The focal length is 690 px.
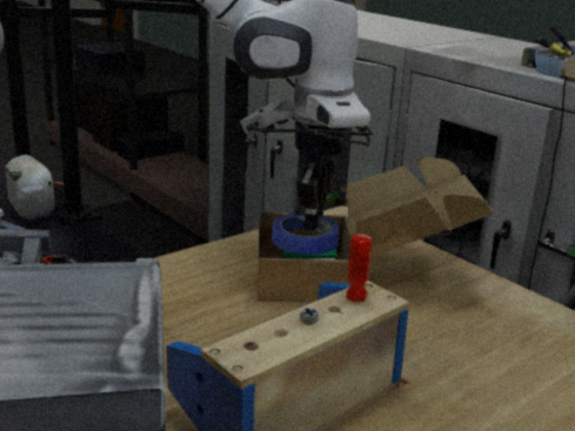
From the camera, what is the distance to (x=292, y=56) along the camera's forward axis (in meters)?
0.955

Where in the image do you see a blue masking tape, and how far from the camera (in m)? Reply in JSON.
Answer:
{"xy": [295, 247], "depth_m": 1.030}

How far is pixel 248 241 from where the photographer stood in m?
1.242

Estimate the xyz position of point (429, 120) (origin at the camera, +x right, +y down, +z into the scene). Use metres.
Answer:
(0.381, -0.255, 1.839)

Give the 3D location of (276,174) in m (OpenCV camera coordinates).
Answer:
(-0.034, -0.135, 2.265)

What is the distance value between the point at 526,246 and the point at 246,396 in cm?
120.8

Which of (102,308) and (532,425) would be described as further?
(532,425)

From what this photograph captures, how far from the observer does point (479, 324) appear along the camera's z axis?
1.007 meters

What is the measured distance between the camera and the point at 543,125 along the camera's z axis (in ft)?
5.163

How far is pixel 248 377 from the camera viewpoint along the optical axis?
67.5cm

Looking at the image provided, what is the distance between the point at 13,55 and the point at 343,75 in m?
0.934

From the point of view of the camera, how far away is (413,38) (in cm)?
200.7

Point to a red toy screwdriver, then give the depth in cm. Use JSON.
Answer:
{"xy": [356, 250], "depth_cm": 78.9}

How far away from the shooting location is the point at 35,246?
24.73 inches

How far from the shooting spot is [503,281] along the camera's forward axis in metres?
1.137

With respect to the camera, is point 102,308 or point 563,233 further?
point 563,233

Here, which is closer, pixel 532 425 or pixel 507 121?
pixel 532 425

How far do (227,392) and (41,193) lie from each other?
92.4 cm

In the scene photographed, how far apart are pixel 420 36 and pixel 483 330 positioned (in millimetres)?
1259
